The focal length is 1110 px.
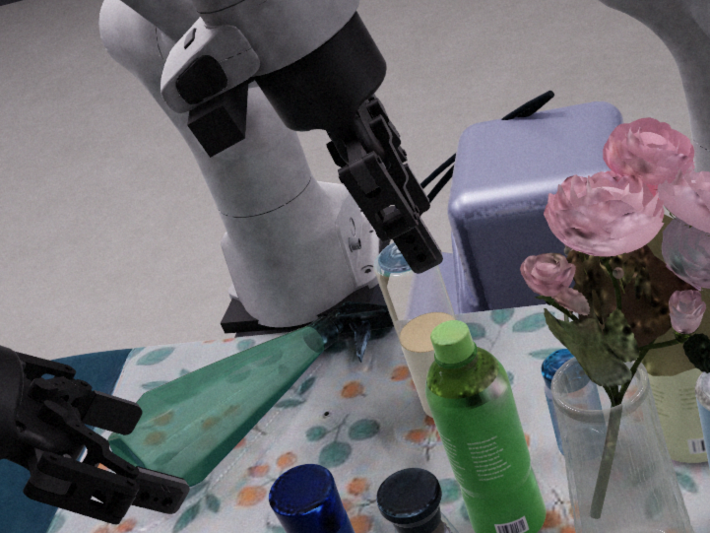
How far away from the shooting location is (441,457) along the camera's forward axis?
1.009 meters

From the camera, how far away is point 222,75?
648 mm

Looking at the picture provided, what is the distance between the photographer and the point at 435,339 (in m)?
0.808

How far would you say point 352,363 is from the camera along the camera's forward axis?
1.156 m

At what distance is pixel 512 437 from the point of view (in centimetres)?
84.2

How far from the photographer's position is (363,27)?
669 mm

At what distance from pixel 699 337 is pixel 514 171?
628 mm

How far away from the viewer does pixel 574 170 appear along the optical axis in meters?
1.271

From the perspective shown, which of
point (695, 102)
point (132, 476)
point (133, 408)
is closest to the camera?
point (132, 476)

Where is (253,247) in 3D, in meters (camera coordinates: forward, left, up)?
(1.188, 0.109, 0.020)

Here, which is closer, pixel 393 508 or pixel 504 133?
pixel 393 508

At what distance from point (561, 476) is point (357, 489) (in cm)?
18.4

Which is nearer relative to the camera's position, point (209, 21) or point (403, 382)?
point (209, 21)

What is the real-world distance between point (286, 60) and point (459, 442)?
34.2cm

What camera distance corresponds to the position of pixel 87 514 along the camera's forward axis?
0.606 meters

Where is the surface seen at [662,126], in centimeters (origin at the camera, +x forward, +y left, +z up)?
(70.5, -19.4, 8.8)

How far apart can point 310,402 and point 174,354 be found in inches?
8.51
